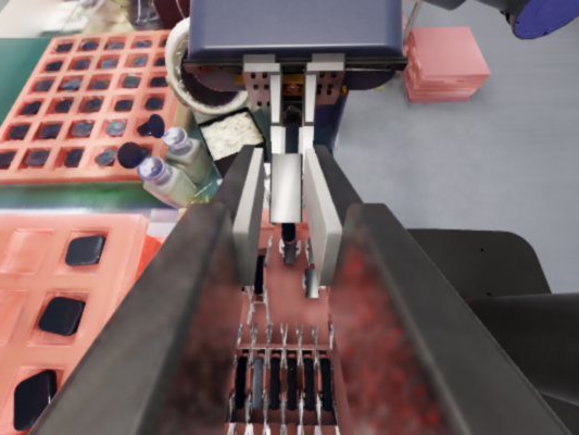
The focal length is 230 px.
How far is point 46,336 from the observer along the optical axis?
229 millimetres

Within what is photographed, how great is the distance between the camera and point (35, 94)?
491 millimetres

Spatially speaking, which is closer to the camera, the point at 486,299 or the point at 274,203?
the point at 274,203

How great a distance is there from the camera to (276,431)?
0.226m

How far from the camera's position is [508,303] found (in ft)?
1.402

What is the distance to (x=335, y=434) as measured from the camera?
22.5 cm

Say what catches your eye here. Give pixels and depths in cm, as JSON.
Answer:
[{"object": "full red cell tray", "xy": [46, 174], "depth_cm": 41.2}, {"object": "black rounded square block", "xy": [61, 321], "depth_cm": 22.5}]

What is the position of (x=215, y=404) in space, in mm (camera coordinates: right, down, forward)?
(-11, 27, 32)

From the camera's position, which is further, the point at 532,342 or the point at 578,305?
the point at 532,342

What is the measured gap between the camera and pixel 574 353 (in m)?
0.307

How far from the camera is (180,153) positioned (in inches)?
14.52

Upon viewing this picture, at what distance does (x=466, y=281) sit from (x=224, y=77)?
0.802 m

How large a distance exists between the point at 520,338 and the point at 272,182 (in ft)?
1.667

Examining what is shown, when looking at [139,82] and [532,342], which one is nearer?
[532,342]

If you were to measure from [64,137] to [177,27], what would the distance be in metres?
0.325

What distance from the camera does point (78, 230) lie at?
10.31 inches

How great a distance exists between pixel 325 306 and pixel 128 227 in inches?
9.91

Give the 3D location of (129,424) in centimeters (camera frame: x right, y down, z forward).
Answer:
(-1.1, 1.5, 1.6)
